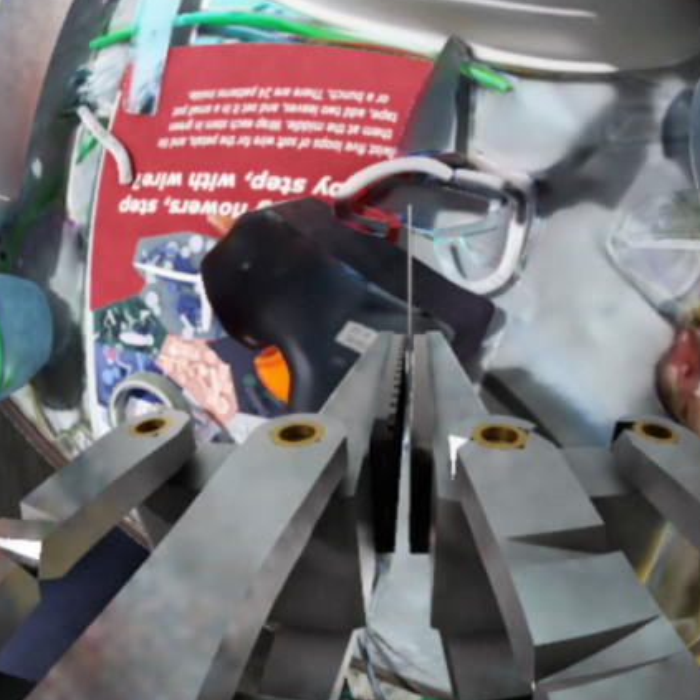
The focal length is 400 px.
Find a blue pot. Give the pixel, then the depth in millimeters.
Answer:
(2, 343), 161 millimeters

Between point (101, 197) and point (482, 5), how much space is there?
0.639ft

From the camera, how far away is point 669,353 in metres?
0.155

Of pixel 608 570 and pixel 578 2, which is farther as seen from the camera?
pixel 578 2

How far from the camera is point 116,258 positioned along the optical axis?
0.594ft

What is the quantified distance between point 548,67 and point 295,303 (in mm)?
152

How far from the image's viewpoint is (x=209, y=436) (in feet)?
0.641

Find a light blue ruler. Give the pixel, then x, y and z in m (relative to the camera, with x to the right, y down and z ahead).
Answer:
(149, 68), at (-0.104, -0.140, 0.152)

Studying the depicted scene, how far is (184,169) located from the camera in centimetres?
16.6

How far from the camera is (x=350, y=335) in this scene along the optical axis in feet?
0.475

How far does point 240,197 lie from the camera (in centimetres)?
16.5

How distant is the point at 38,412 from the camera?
0.220m

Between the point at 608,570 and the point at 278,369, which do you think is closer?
the point at 608,570

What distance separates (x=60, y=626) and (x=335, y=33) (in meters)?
0.591

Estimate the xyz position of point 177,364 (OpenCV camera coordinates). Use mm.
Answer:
(-86, 6, 189)

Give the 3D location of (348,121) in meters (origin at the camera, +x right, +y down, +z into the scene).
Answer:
(-0.003, -0.096, 0.151)

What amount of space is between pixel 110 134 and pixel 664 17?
261 millimetres

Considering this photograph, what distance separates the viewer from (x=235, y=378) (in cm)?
18.5

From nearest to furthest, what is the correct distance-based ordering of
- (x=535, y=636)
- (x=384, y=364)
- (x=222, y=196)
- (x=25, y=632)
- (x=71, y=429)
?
1. (x=535, y=636)
2. (x=384, y=364)
3. (x=222, y=196)
4. (x=71, y=429)
5. (x=25, y=632)
